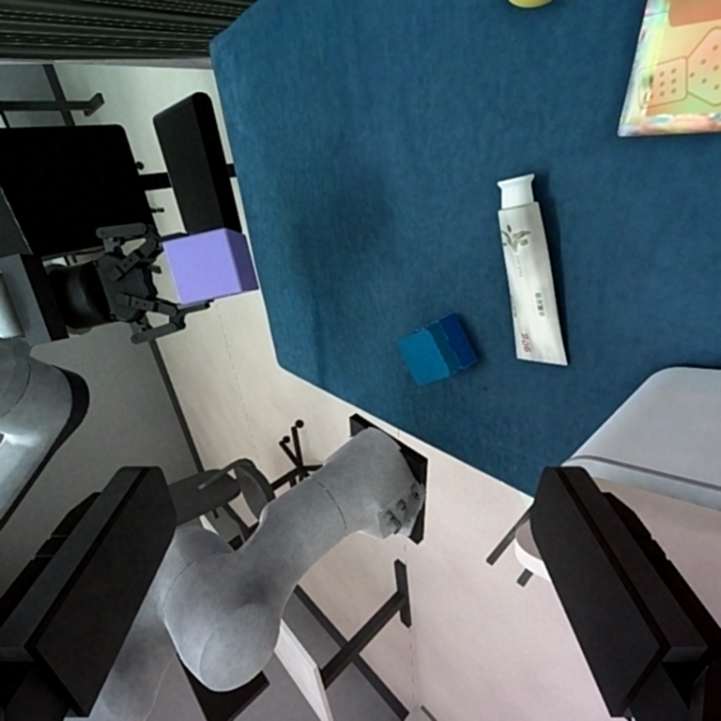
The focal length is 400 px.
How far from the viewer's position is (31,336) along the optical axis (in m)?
0.409

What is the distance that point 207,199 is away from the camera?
1.380m

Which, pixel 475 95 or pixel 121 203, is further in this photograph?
pixel 121 203

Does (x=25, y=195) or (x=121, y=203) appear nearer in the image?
(x=25, y=195)

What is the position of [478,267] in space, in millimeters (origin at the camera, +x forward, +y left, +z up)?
(432, -129, 102)

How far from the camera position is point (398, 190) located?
47.2cm

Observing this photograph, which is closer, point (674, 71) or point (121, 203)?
point (674, 71)

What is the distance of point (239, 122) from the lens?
2.169 ft

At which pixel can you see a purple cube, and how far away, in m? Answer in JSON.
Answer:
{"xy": [198, 262], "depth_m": 0.433}

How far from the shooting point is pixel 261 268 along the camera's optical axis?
79.7 centimetres

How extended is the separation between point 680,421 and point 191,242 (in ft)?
1.497

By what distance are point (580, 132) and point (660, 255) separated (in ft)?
0.382

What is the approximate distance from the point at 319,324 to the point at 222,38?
46.6 centimetres

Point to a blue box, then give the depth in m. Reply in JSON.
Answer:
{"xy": [450, 351], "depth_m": 0.460}

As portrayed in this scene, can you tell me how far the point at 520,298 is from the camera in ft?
1.279

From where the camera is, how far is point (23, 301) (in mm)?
402

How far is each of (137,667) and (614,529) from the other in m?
0.576

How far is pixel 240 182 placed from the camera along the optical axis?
0.731m

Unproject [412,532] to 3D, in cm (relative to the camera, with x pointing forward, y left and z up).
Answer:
(72.1, -9.5, -31.4)
